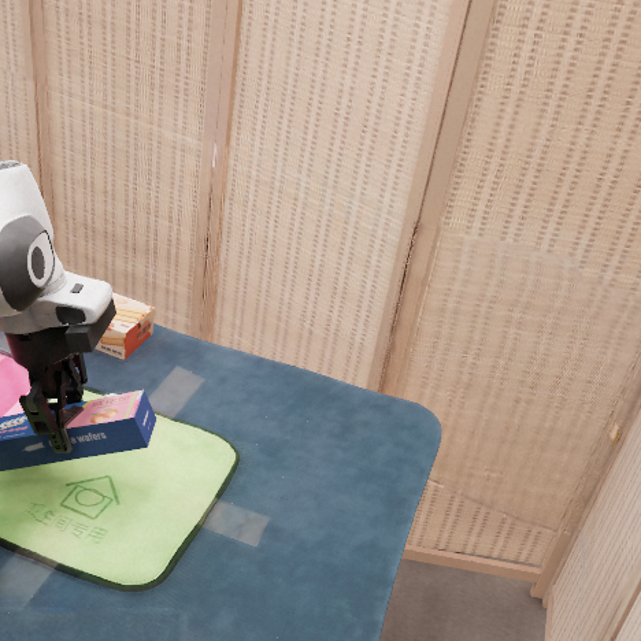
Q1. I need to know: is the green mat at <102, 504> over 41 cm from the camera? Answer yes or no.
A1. yes

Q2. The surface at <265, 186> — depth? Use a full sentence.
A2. The camera is separated from the surface at <265, 186> by 165 cm.

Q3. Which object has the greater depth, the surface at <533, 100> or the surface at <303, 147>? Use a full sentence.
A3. Of the surface at <533, 100> and the surface at <303, 147>, the one sitting further away is the surface at <303, 147>.

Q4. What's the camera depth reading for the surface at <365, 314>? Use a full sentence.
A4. The camera depth at the surface at <365, 314> is 161 cm.

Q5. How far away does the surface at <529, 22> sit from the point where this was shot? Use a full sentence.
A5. Seen from the camera, the surface at <529, 22> lies at a depth of 128 cm.

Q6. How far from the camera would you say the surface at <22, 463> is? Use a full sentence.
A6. From the viewpoint of this photo, the surface at <22, 463> is 99 cm away.

